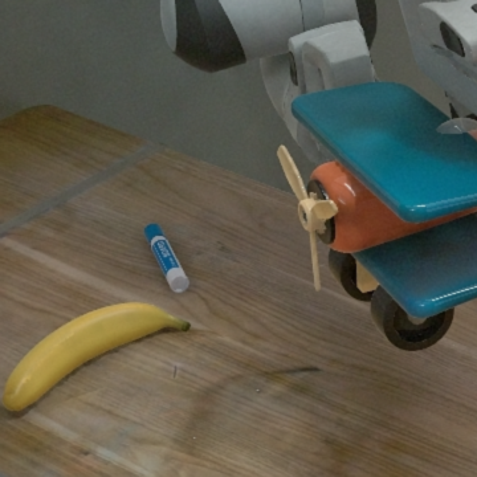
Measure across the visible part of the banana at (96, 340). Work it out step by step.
True size ≈ 16.2 cm
Edge pixels: (5, 384), (162, 310)
Apparent size = √((162 - 5)² + (384 - 310)²) = 174 px
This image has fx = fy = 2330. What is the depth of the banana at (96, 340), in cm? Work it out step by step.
Depth = focal length · true size / apparent size = 2330 · 16.2 / 174 = 216.9 cm
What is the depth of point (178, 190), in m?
2.358
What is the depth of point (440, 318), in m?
1.804
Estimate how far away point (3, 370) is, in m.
2.095
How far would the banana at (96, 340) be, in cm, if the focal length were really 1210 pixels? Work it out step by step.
Depth = focal length · true size / apparent size = 1210 · 16.2 / 174 = 112.7 cm
